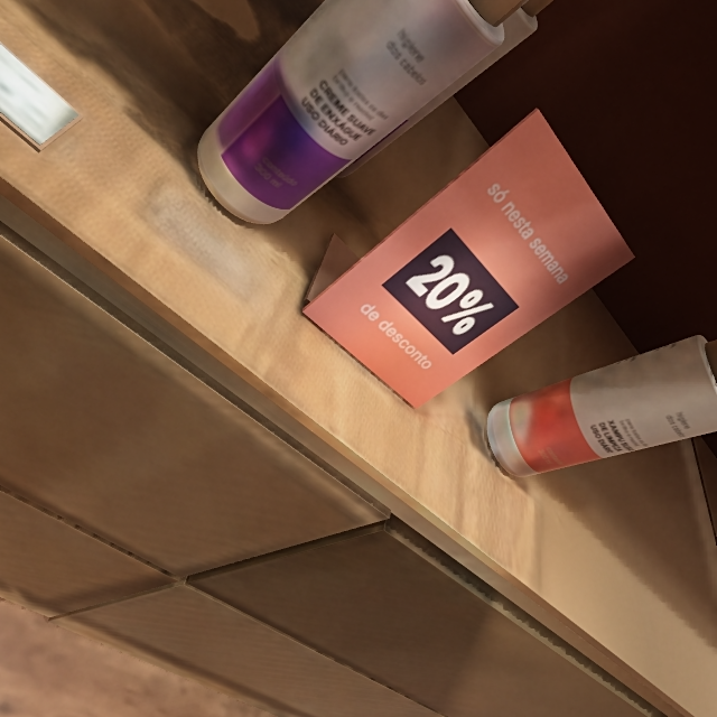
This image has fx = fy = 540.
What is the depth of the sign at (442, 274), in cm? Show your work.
Real size ~ 15.0 cm
Opposite edges: (340, 343), (585, 180)
Size in pixels = sqrt((585 - 340)**2 + (343 - 180)**2) = 294 px
Distance = focal length * real size / size in pixels = 540 * 15.0 / 294 = 27.6 cm
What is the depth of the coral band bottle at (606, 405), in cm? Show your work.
Real size ~ 5.7 cm
Opposite edges: (597, 368), (618, 454)
Size in pixels = sqrt((618 - 597)**2 + (454 - 368)**2) = 89 px
Distance = focal length * real size / size in pixels = 540 * 5.7 / 89 = 34.6 cm
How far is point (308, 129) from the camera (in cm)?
23.6
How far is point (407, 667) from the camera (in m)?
0.542
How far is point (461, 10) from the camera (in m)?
0.193
